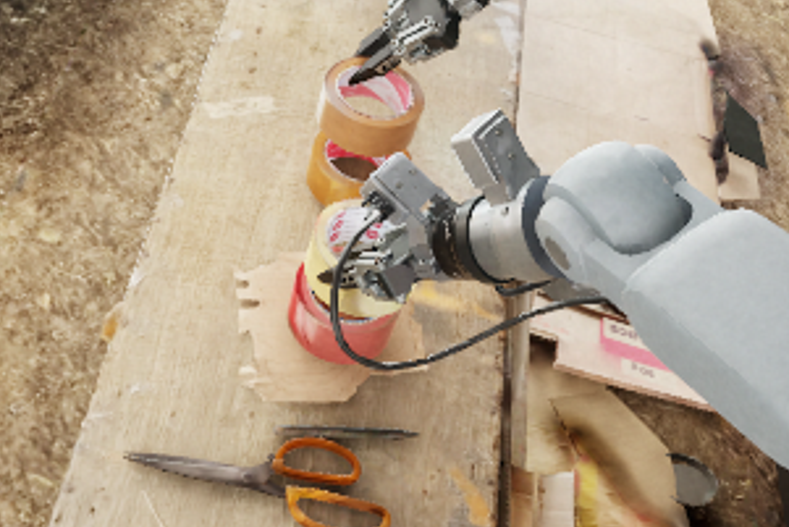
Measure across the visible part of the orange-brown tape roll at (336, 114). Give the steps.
Real span: about 10.1 cm
Edges: (320, 95), (418, 120)
Span in pixels = sqrt((418 - 320)^2 + (120 - 95)^2) = 101 px
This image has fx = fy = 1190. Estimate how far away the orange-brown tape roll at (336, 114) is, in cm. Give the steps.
Distance from the camera = focal length * real span / span in pixels = 1190 * 10.1 / 101 = 119.0 cm
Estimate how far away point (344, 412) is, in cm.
106.7
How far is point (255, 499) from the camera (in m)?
0.991
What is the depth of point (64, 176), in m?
1.537
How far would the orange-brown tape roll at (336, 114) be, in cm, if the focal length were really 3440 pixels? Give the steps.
Distance from the camera = focal length * real span / span in pixels = 3440 * 10.1 / 101 = 344.0 cm
